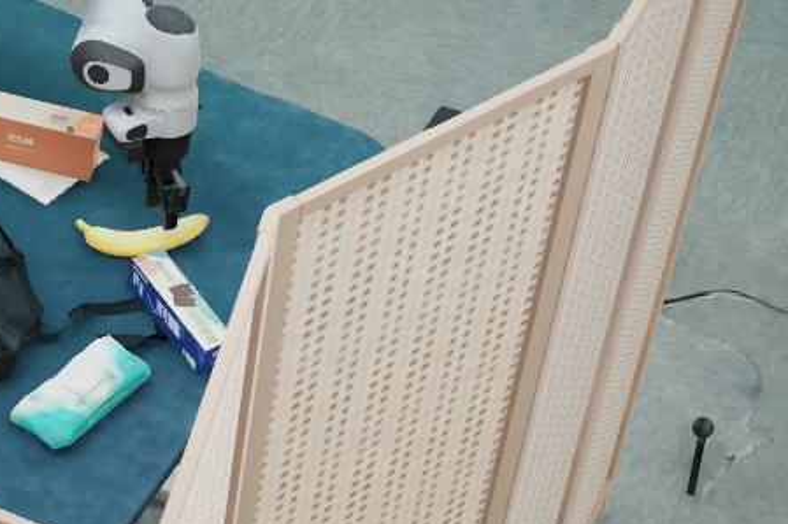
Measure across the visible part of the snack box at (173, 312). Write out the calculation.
Real size ≈ 7.4 cm
Opposite edges: (158, 325), (198, 293)
Size in pixels = √((198 − 158)² + (325 − 293)²) = 51 px
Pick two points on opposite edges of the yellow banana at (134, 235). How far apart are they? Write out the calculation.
Real size ≈ 16.6 cm
Opposite edges: (86, 238), (198, 233)
Size in pixels = √((198 − 86)² + (238 − 233)²) = 112 px
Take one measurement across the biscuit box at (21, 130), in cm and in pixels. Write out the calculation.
Real size ≈ 10.1 cm
Opposite edges: (13, 164), (29, 98)
Size in pixels = √((29 − 13)² + (164 − 98)²) = 68 px
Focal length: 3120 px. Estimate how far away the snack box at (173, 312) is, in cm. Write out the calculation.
Distance = focal length × real size ÷ size in pixels = 3120 × 7.4 ÷ 51 = 452.7 cm
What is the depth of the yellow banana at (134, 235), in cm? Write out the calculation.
Distance = focal length × real size ÷ size in pixels = 3120 × 16.6 ÷ 112 = 462.4 cm
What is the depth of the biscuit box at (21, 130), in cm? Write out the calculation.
Distance = focal length × real size ÷ size in pixels = 3120 × 10.1 ÷ 68 = 463.4 cm
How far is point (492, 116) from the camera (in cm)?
334.7
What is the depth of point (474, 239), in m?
3.512
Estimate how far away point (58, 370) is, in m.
4.388
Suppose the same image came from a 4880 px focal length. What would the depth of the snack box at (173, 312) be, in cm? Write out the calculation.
Distance = focal length × real size ÷ size in pixels = 4880 × 7.4 ÷ 51 = 708.1 cm
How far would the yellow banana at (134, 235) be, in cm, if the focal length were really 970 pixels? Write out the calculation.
Distance = focal length × real size ÷ size in pixels = 970 × 16.6 ÷ 112 = 143.8 cm
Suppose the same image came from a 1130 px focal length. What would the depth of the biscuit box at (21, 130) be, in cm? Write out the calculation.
Distance = focal length × real size ÷ size in pixels = 1130 × 10.1 ÷ 68 = 167.8 cm
